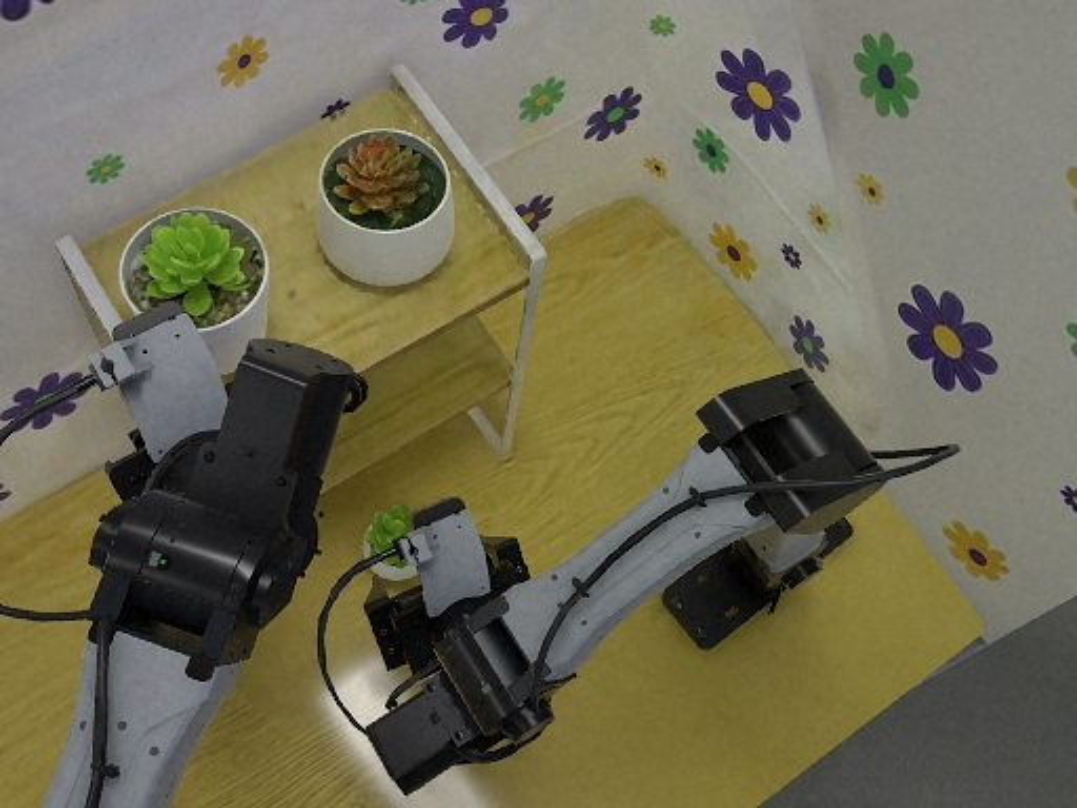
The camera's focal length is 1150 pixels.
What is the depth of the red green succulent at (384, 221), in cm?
81.3
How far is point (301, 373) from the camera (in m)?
0.568
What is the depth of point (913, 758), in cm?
179.3
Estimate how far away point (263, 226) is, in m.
0.852
